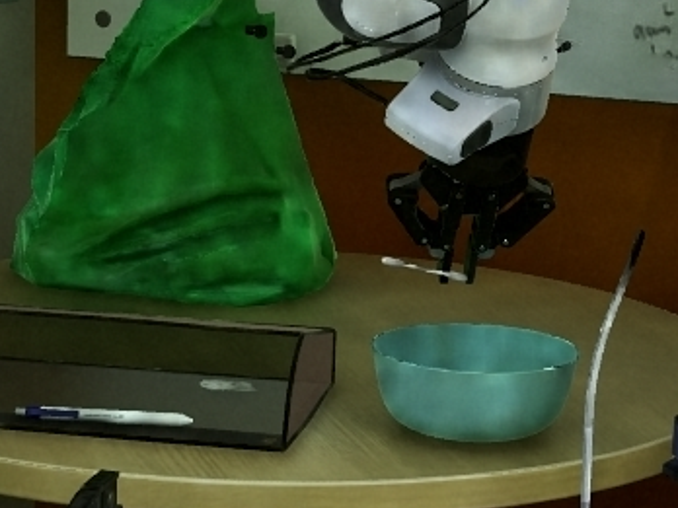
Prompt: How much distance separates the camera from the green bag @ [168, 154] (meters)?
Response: Maybe 1.97 m.

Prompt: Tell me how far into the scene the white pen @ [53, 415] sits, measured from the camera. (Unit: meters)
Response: 1.59 m, roughly.

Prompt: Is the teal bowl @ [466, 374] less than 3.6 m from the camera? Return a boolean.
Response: true

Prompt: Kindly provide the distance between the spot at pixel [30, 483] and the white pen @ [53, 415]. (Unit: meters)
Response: Straight line: 0.10 m.

